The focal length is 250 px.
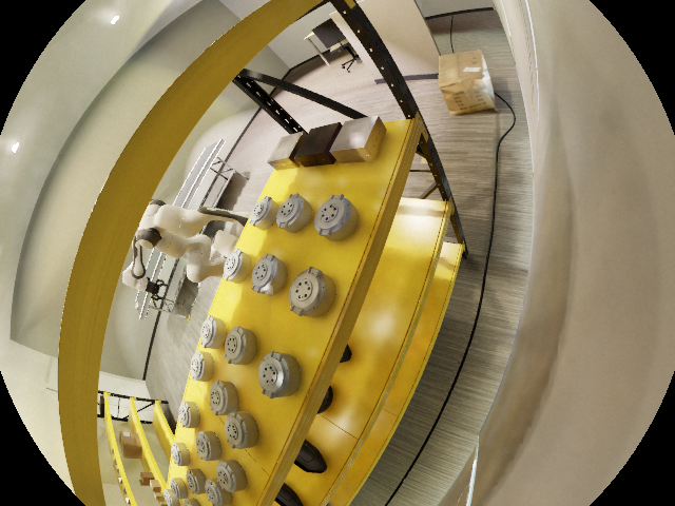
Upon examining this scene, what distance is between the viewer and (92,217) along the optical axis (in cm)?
13.6

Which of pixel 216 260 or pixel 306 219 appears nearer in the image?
pixel 306 219

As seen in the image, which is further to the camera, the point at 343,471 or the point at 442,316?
the point at 442,316

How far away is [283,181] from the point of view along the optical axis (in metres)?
0.75

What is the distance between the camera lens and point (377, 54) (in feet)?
1.29

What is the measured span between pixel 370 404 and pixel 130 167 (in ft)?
2.86

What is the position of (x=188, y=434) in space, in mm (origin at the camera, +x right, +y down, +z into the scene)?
(-516, 629, 575)

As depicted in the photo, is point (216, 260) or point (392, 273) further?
point (216, 260)

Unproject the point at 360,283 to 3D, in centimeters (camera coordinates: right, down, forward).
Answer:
(4.3, 5.7, 46.6)

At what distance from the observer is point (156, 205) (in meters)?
0.82

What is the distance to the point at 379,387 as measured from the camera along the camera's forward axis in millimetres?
734

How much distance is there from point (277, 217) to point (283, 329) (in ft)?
0.90

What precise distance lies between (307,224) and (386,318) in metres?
0.45

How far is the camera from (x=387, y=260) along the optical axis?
90.6 centimetres

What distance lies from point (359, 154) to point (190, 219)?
67.9cm

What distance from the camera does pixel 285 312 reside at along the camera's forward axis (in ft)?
1.74

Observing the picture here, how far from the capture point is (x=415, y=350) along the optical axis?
1.09 meters
